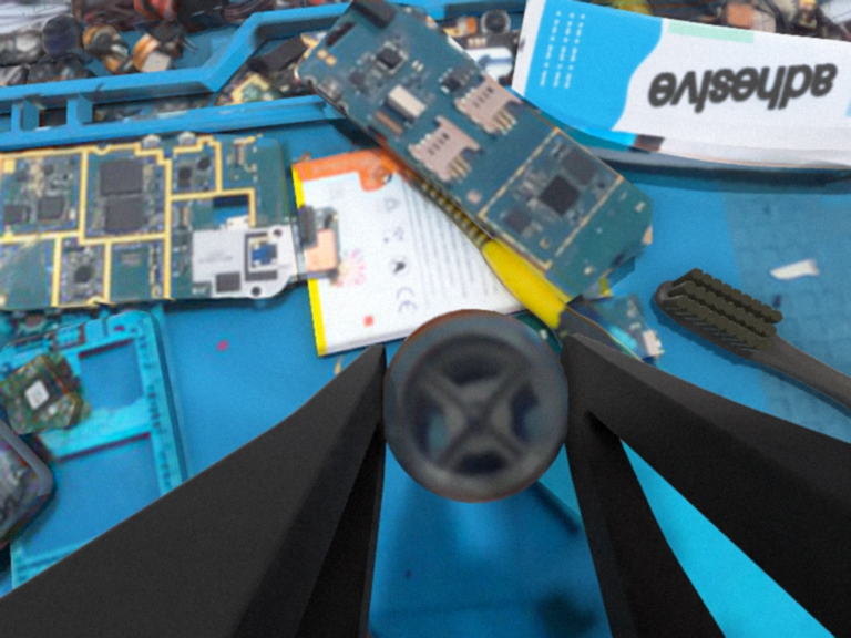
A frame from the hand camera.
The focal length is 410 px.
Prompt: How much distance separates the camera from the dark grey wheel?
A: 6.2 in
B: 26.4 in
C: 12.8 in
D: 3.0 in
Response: D

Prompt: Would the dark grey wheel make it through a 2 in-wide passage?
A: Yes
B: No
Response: A

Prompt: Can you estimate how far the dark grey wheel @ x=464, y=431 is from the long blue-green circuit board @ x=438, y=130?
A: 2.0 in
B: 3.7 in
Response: B

